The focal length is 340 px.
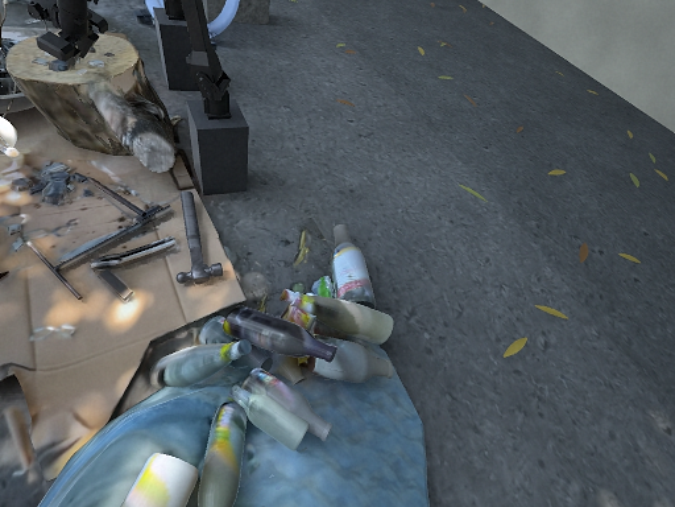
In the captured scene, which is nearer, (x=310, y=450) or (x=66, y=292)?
(x=310, y=450)

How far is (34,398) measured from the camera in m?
0.642

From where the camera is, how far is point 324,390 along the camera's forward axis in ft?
2.461

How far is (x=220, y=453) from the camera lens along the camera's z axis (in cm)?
56.2

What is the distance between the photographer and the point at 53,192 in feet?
3.059

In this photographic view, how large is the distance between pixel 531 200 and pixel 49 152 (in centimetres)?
183.6

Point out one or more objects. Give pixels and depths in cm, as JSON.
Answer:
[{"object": "wooden log", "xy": [114, 116], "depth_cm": 94.0}, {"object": "empty bottles", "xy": [356, 366], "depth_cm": 75.8}, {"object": "dark grey hammer", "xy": [186, 198], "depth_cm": 99.7}, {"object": "blue-grey angular fragment", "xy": [56, 193], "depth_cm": 93.2}, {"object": "bottle", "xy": [218, 461], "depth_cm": 55.2}, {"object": "brown cardboard sheet", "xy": [38, 347], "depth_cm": 70.4}]

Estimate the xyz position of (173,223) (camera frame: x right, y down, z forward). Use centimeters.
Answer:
(-47.1, -8.5, 98.0)

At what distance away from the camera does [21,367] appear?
26.06 inches

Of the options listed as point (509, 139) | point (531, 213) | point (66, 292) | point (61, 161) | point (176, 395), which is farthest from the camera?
point (509, 139)

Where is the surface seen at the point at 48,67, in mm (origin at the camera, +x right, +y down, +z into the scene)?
(-784, -502, 925)

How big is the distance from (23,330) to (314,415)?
63.5cm

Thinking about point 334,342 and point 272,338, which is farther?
point 334,342

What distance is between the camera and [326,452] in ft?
2.169

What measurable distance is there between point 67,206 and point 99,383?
1.719 ft

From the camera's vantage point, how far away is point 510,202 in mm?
1503

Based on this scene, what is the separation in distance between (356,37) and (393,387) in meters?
2.224

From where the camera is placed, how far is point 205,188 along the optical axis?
3.525 ft
